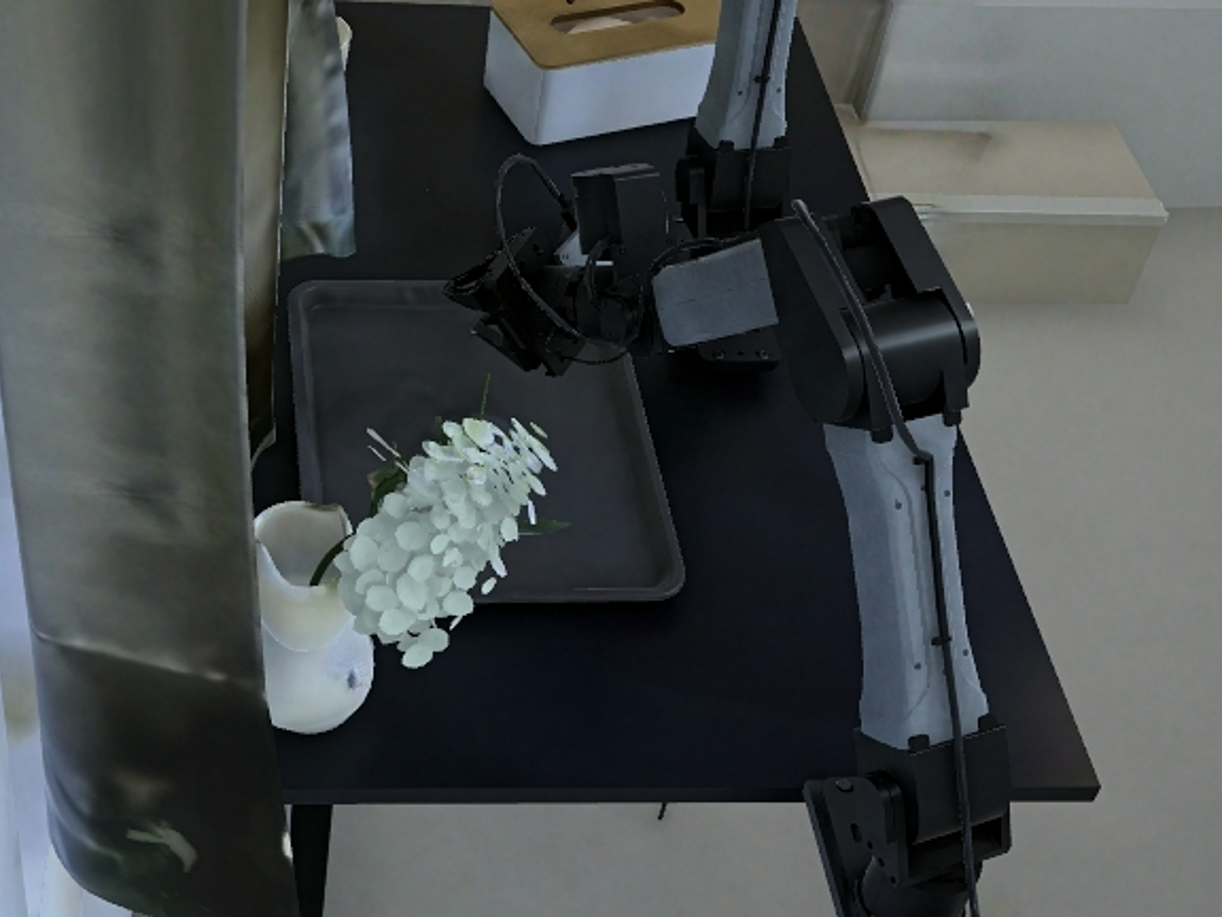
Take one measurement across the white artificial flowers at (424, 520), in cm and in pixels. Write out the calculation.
Actual size ≈ 14.7 cm
Edges: (344, 600), (521, 425)
Size in pixels = √((521 − 344)² + (600 − 425)²) = 249 px
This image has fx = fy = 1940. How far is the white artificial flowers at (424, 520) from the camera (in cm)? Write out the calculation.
Distance = focal length × actual size / size in pixels = 1940 × 14.7 / 249 = 114.5 cm
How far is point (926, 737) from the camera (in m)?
1.138
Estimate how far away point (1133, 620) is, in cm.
246.1
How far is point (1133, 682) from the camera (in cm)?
238.7
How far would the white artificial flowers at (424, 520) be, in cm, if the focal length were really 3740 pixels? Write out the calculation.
Distance = focal length × actual size / size in pixels = 3740 × 14.7 / 249 = 220.8 cm
